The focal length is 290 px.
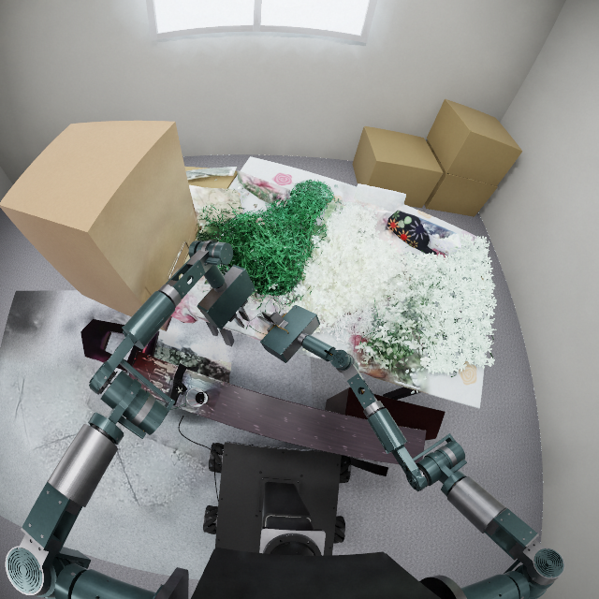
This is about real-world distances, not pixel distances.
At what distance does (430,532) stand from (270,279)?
177.1 cm

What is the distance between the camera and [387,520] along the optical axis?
1.298 m

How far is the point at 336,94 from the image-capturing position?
1.882 meters

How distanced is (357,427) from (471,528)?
1368 mm

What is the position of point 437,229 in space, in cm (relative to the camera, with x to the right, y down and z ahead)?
(53.2, -26.9, 102.1)

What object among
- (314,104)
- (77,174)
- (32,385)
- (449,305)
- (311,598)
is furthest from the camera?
(314,104)

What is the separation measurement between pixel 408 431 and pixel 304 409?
440mm

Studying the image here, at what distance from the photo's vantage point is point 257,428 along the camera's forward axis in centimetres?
100.8

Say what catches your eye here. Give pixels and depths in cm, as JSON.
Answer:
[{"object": "cardboard box", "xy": [115, 196], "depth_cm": 48.0}, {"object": "bench", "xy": [328, 439], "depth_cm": 101.5}]

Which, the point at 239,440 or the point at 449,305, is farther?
the point at 239,440

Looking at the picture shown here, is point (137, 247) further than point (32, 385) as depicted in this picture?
No

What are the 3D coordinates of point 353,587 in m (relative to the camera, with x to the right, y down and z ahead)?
(0.076, 0.406, 0.265)

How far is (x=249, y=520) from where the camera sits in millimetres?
1048

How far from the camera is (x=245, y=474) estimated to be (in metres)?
1.147

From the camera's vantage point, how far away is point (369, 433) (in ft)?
3.400

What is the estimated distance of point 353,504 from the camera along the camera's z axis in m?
1.339

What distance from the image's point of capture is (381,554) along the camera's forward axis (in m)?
0.378

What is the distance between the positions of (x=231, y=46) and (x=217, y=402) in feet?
7.239
